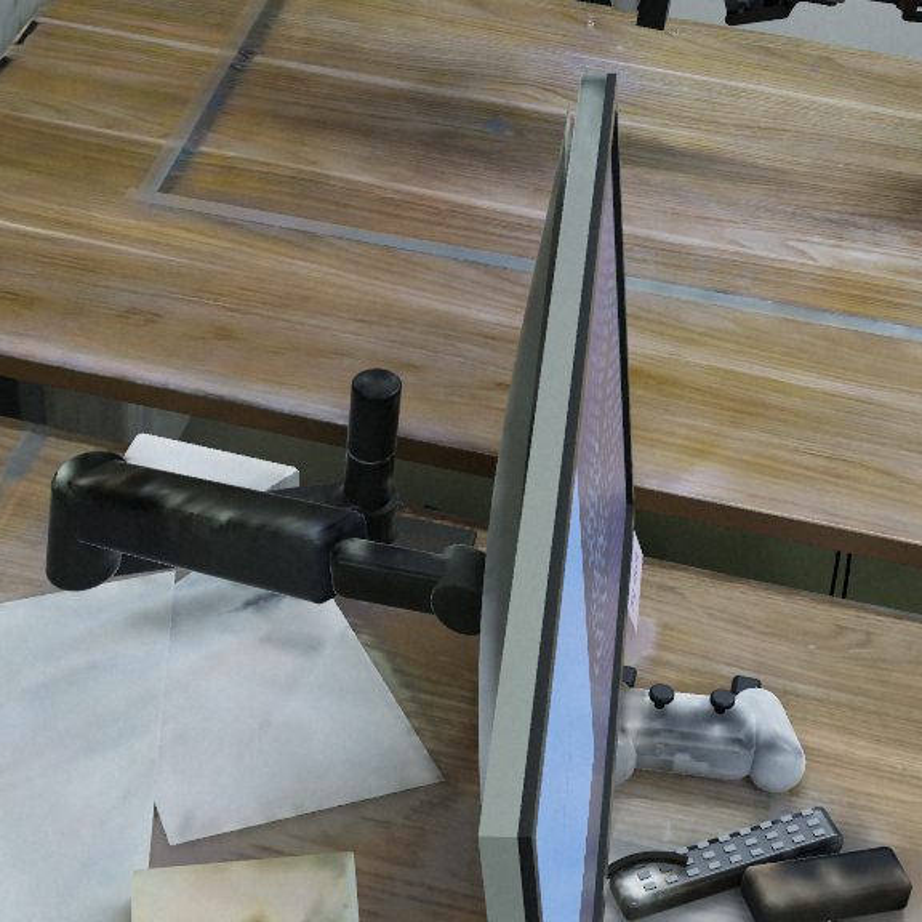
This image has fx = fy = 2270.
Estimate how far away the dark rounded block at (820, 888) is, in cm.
152.7
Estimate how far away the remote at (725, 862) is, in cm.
154.2
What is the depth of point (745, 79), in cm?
225.5
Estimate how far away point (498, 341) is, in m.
1.924
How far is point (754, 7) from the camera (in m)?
2.061
